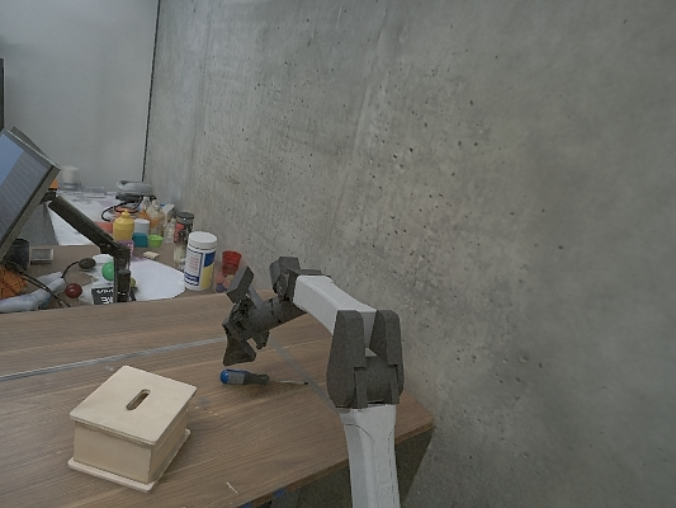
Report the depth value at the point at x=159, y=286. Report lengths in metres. 1.660 m.
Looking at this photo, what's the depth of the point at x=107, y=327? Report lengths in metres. 1.120 m.
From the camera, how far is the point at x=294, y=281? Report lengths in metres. 0.766 m.
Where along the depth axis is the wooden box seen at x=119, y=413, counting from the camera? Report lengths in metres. 0.718 m.
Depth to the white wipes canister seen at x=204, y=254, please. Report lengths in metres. 1.651 m.
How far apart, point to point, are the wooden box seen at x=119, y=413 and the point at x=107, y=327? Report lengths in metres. 0.471 m.
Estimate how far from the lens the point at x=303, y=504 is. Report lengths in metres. 1.552 m.
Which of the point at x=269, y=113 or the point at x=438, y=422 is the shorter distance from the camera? The point at x=438, y=422.
